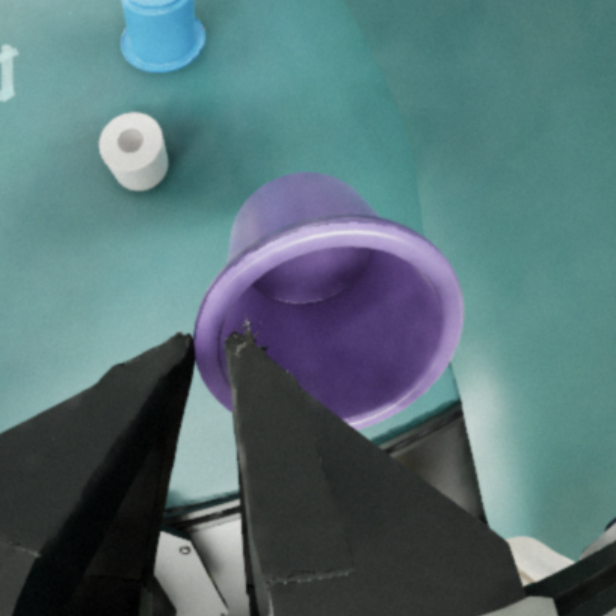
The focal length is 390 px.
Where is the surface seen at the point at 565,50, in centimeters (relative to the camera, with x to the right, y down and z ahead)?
(17.3, -15.3, 17.1)

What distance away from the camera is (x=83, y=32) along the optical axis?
0.24 m

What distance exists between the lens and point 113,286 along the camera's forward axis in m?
0.26

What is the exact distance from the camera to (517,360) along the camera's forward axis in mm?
290

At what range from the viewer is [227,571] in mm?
290

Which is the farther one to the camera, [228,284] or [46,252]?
[46,252]

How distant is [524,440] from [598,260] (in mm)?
173

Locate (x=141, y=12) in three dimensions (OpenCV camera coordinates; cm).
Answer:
(-10.7, -20.5, 19.4)

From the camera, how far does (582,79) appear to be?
6.76 inches

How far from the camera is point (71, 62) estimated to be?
240 millimetres

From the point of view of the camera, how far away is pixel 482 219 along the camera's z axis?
285 mm

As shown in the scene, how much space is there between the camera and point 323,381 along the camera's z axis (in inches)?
5.32

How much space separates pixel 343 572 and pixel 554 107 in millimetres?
280

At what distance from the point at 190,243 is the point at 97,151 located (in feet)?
0.35

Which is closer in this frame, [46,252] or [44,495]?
[44,495]

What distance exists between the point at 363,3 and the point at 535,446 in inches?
17.21

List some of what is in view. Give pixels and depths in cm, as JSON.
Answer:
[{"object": "blue cup", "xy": [168, 8], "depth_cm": 19.9}]

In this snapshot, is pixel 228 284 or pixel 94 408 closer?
pixel 94 408
